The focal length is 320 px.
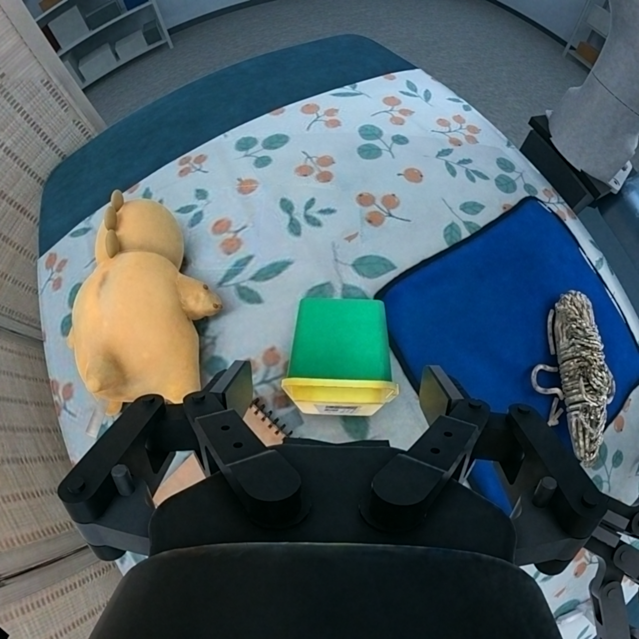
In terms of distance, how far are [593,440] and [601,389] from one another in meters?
0.05

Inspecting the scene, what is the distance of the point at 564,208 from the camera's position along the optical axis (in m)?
0.32

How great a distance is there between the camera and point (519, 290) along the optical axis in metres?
0.29

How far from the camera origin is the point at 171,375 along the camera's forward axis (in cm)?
23.4

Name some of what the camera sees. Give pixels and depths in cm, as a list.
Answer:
- yellow plush toy [126, 289]: 20.4 cm
- box [353, 369]: 19.5 cm

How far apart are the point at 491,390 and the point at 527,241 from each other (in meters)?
0.18

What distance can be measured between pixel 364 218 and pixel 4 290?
0.70 meters

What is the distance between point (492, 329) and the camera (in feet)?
0.92

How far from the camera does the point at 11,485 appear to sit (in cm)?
25.6

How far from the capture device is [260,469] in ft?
0.20

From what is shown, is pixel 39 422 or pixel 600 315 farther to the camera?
pixel 39 422

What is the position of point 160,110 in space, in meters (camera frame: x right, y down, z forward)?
(-0.277, -0.364, 0.418)

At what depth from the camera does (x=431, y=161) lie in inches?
13.65

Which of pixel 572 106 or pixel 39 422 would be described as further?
pixel 39 422

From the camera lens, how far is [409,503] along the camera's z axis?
0.05 meters

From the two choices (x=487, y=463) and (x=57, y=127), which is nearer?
(x=487, y=463)

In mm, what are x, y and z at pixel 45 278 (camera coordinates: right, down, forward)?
(-393, -58, 330)

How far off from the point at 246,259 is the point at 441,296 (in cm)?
20.0
